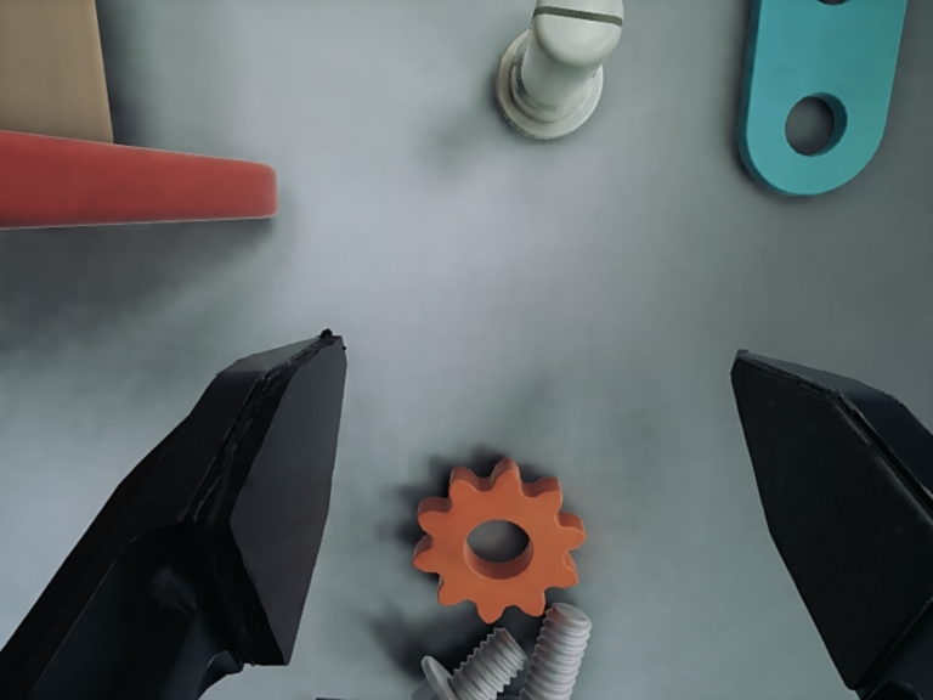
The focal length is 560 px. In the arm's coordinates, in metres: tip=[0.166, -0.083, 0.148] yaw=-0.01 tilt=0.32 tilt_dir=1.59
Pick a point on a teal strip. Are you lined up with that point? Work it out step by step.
Teal strip: pixel (810, 44)
Spot straight below the gripper: (518, 298)
Gap right in the image ≈ 0.069 m
Gap up in the image ≈ 0.067 m
Image right, in the arm's axes = (cos(yaw), sin(yaw)) = (cos(-0.01), sin(-0.01)) = (1.000, -0.010)
Image up, in the arm's axes = (-sin(yaw), cos(yaw)) = (0.010, 1.000)
Move = gap right × image right + gap up × image up = 0.069 × (1.000, -0.010) + 0.067 × (0.010, 1.000) = (0.070, 0.066) m
Goal = tip + move = (0.166, -0.083) + (0.070, 0.066) = (0.236, -0.017) m
Distance to move = √(0.070² + 0.066²) = 0.096 m
Lined up (within 0.02 m)? 0.096 ≥ 0.02, so no
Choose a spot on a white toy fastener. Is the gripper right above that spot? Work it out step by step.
White toy fastener: pixel (546, 106)
Spot straight below the gripper: (518, 298)
Gap right in the image ≈ 0.004 m
Gap up in the image ≈ 0.049 m
Image right, in the arm's axes = (cos(yaw), sin(yaw)) = (cos(-0.01), sin(-0.01)) = (1.000, -0.010)
Image up, in the arm's axes = (-sin(yaw), cos(yaw)) = (0.010, 1.000)
Move = gap right × image right + gap up × image up = 0.004 × (1.000, -0.010) + 0.049 × (0.010, 1.000) = (0.004, 0.049) m
Goal = tip + move = (0.166, -0.083) + (0.004, 0.049) = (0.170, -0.034) m
Distance to move = √(0.004² + 0.049²) = 0.049 m
Lined up (within 0.02 m)? 0.049 ≥ 0.02, so no
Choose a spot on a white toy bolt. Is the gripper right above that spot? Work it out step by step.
White toy bolt: pixel (510, 658)
Spot straight below the gripper: (518, 298)
Gap right in the image ≈ 0.003 m
Gap up in the image ≈ -0.115 m
Image right, in the arm's axes = (cos(yaw), sin(yaw)) = (cos(-0.01), sin(-0.01)) = (1.000, -0.010)
Image up, in the arm's axes = (-sin(yaw), cos(yaw)) = (0.010, 1.000)
Move = gap right × image right + gap up × image up = 0.003 × (1.000, -0.010) + (-0.115) × (0.010, 1.000) = (0.002, -0.115) m
Goal = tip + move = (0.166, -0.083) + (0.002, -0.115) = (0.168, -0.198) m
Distance to move = √(0.002² + (-0.115)²) = 0.115 m
Lined up (within 0.02 m)? 0.115 ≥ 0.02, so no
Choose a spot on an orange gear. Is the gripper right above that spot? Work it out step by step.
Orange gear: pixel (524, 592)
Spot straight below the gripper: (518, 298)
Gap right in the image ≈ 0.007 m
Gap up in the image ≈ -0.093 m
Image right, in the arm's axes = (cos(yaw), sin(yaw)) = (cos(-0.01), sin(-0.01)) = (1.000, -0.010)
Image up, in the arm's axes = (-sin(yaw), cos(yaw)) = (0.010, 1.000)
Move = gap right × image right + gap up × image up = 0.007 × (1.000, -0.010) + (-0.093) × (0.010, 1.000) = (0.006, -0.093) m
Goal = tip + move = (0.166, -0.083) + (0.006, -0.093) = (0.172, -0.176) m
Distance to move = √(0.006² + (-0.093)²) = 0.093 m
Lined up (within 0.02 m)? 0.093 ≥ 0.02, so no
